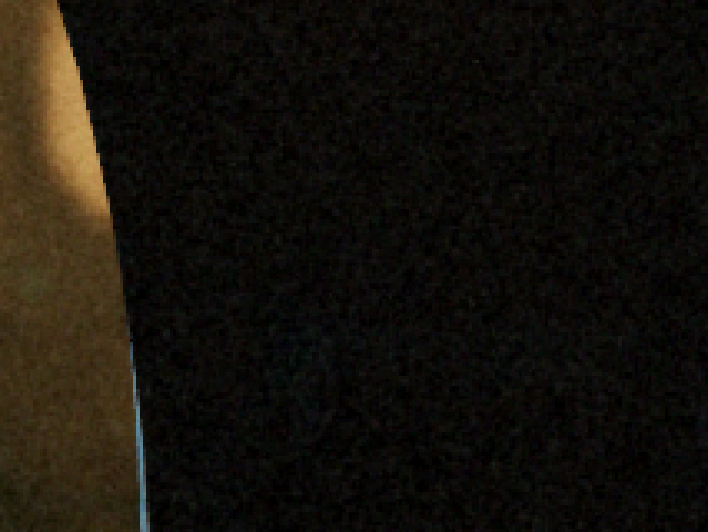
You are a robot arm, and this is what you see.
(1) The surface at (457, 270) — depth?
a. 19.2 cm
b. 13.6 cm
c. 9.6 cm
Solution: b.
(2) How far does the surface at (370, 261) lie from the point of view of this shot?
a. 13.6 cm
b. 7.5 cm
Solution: a.
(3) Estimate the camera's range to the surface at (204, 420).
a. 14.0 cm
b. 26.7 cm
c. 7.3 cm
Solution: a.
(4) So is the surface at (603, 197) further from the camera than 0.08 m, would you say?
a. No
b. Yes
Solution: b.
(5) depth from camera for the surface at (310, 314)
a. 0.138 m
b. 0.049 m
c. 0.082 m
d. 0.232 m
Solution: a.
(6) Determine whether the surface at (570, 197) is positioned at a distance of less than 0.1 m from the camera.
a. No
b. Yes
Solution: a.
